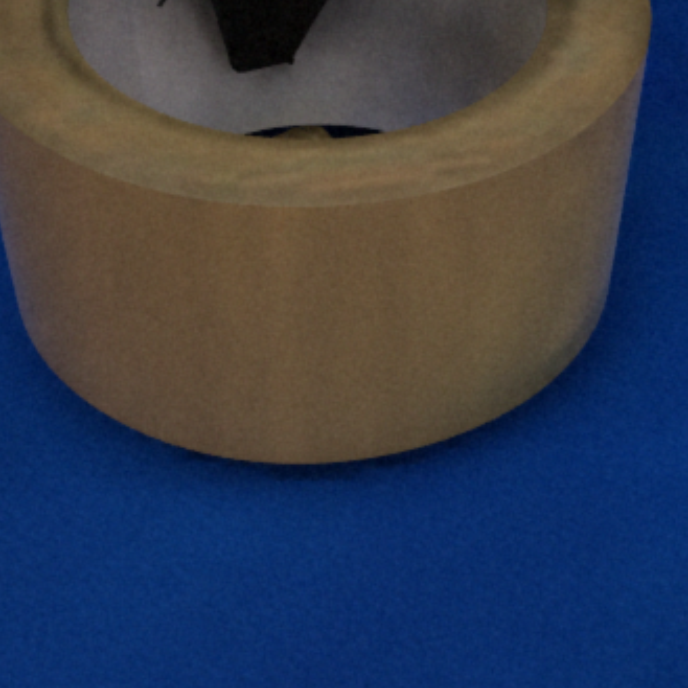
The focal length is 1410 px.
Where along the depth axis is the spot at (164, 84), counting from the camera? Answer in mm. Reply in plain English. Looks like 265 mm.
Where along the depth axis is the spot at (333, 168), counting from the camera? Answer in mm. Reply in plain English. Looks like 190 mm.
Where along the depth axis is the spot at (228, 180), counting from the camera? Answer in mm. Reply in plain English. Looks like 188 mm.
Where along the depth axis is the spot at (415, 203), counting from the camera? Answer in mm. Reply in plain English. Looks like 187 mm.
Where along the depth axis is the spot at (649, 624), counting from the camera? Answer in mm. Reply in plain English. Looks like 204 mm.
